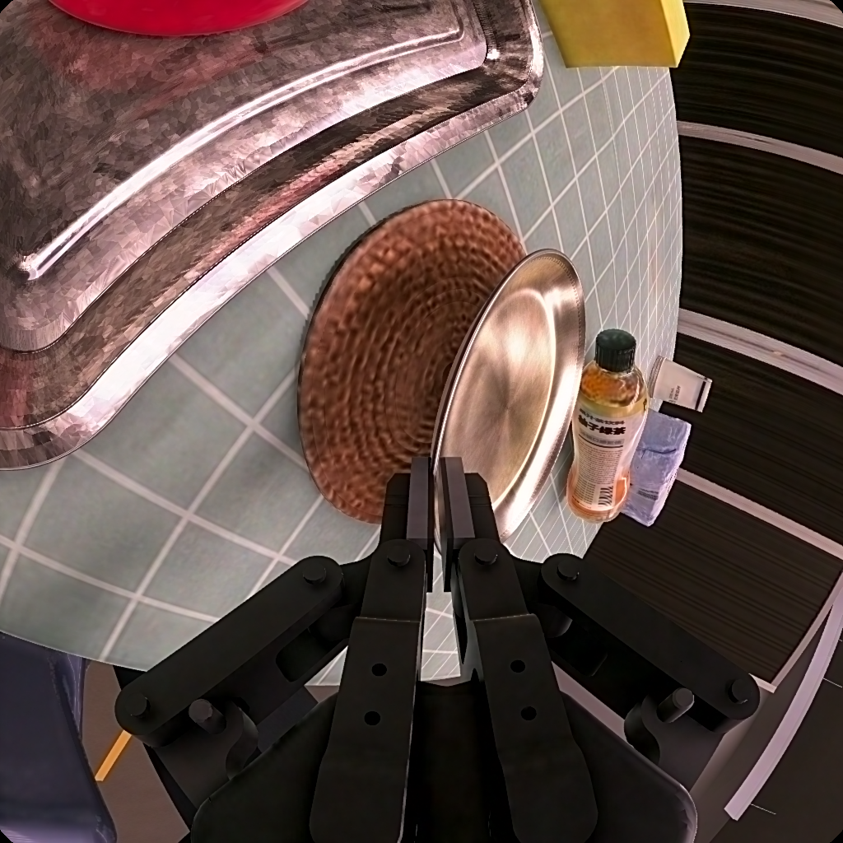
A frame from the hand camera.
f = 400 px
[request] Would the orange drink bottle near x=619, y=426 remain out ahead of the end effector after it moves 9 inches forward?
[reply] No
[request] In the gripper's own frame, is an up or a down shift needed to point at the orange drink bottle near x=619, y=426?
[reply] Down
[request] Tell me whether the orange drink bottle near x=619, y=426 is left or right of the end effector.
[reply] Right
